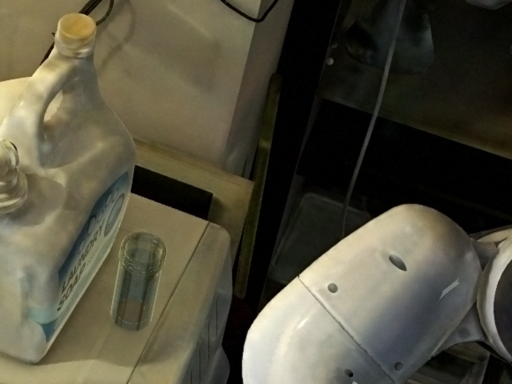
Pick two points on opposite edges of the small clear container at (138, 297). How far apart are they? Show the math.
Actual size ≈ 4.2 cm
Edge pixels: (116, 277), (158, 284)
Size in pixels = √((158 − 116)² + (284 − 277)²) = 43 px
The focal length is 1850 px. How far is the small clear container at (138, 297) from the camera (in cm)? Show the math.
Distance = focal length × actual size / size in pixels = 1850 × 4.2 / 43 = 180.7 cm
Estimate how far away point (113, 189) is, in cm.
178.3
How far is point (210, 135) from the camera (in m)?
2.058
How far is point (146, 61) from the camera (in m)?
2.019
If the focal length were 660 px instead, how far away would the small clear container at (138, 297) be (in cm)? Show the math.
Distance = focal length × actual size / size in pixels = 660 × 4.2 / 43 = 64.5 cm
